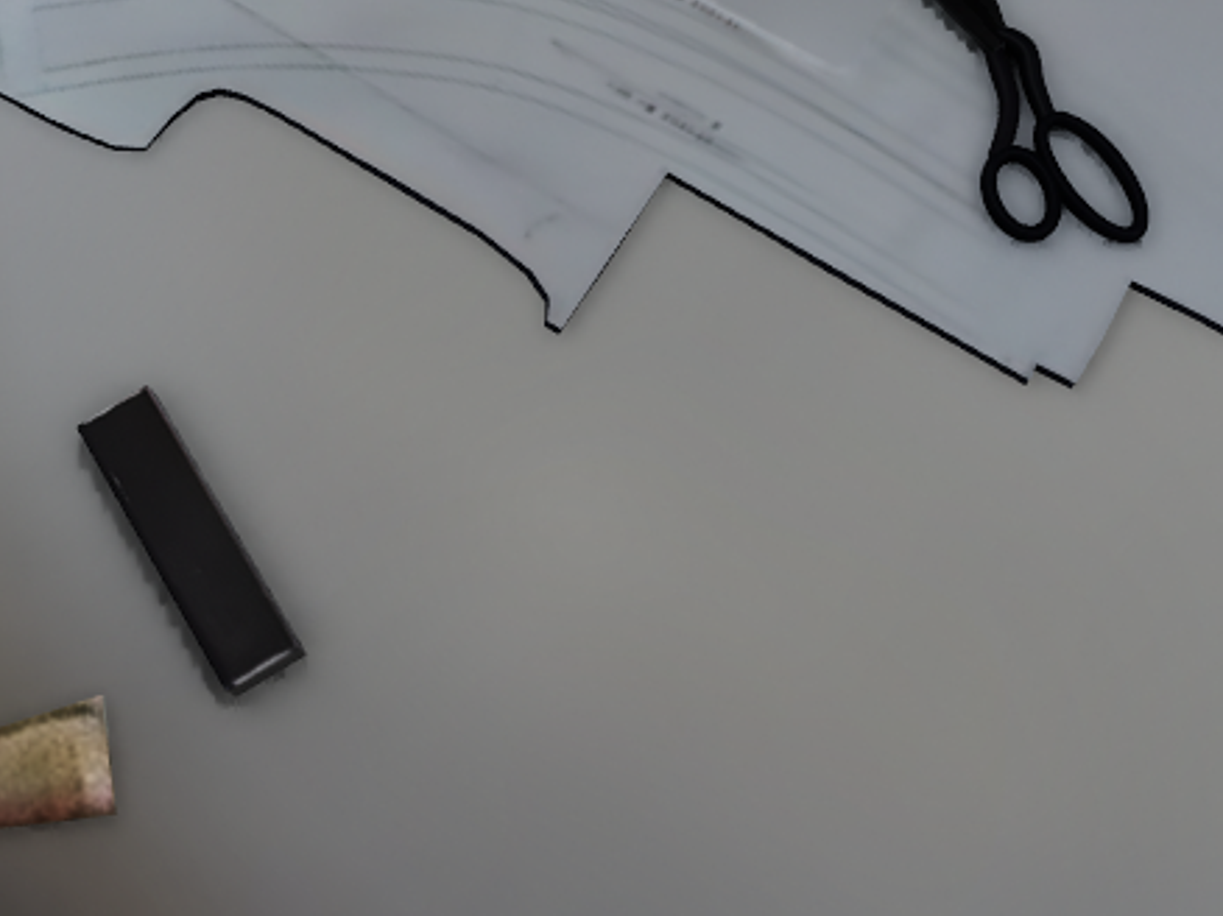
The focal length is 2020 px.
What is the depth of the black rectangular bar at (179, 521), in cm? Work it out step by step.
Physical span ≈ 16.0 cm
Opposite edges: (113, 405), (269, 678)
Span in the image = √((269 − 113)² + (678 − 405)²) = 314 px
Distance from the camera = focal length × physical span / span in the image = 2020 × 16.0 / 314 = 102.9 cm
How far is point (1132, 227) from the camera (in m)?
1.005
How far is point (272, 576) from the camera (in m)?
1.005
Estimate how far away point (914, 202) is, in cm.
102.6
